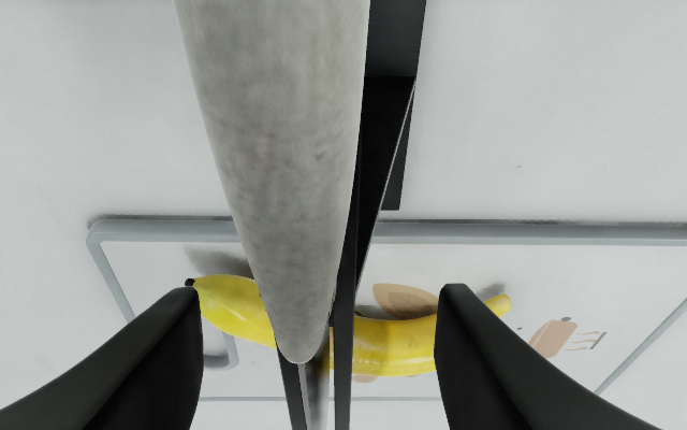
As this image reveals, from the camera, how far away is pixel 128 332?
0.101m

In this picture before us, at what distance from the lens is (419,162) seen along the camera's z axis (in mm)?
259

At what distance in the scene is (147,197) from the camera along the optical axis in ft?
0.897

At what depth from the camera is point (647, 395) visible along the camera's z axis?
48.4 centimetres

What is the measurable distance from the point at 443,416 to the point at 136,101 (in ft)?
1.374

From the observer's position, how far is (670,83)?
8.93 inches

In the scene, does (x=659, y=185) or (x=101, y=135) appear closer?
(x=101, y=135)

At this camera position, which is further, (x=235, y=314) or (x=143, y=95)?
(x=235, y=314)

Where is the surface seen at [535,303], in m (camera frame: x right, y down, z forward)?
(0.123, 0.057, 0.340)

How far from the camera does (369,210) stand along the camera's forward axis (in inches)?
6.57

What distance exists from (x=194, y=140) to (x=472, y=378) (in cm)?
18.7

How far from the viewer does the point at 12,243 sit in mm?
300

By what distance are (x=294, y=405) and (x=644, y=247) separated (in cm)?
23.1

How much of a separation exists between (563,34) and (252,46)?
7.79 inches

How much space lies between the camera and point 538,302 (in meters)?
0.339

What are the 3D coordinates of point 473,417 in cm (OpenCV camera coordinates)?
(2.4, 3.6, 9.6)

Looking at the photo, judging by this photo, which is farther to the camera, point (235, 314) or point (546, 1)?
point (235, 314)

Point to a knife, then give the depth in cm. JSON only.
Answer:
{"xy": [293, 115], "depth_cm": 5.0}
